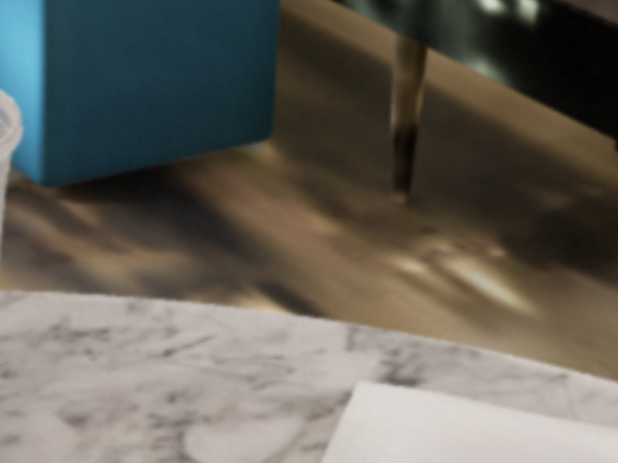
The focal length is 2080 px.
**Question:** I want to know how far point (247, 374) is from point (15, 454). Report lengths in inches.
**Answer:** ~4.6 in

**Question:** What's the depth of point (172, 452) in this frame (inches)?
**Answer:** ~32.6 in

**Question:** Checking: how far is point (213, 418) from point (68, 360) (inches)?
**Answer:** ~3.1 in

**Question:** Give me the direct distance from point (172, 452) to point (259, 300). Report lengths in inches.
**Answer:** ~71.8 in

